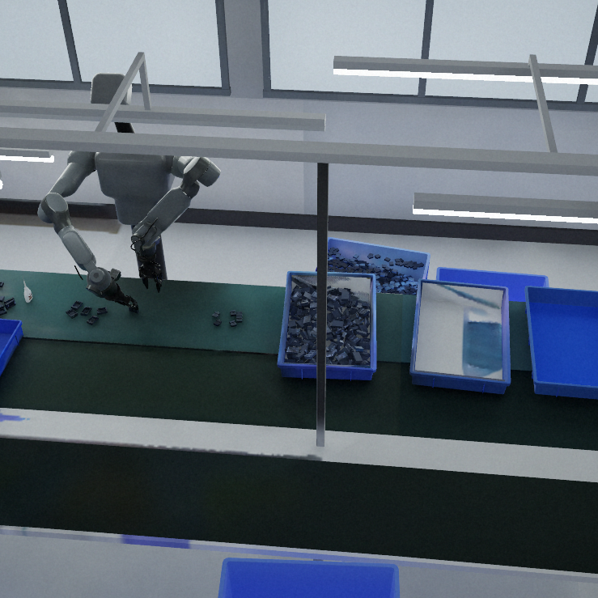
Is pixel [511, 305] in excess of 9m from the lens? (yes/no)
no
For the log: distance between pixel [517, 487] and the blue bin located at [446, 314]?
0.91m
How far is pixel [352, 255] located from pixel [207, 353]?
1.16m
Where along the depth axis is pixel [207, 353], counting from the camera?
3.57m
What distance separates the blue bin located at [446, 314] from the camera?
3.71m
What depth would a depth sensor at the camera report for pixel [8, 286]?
3.89m
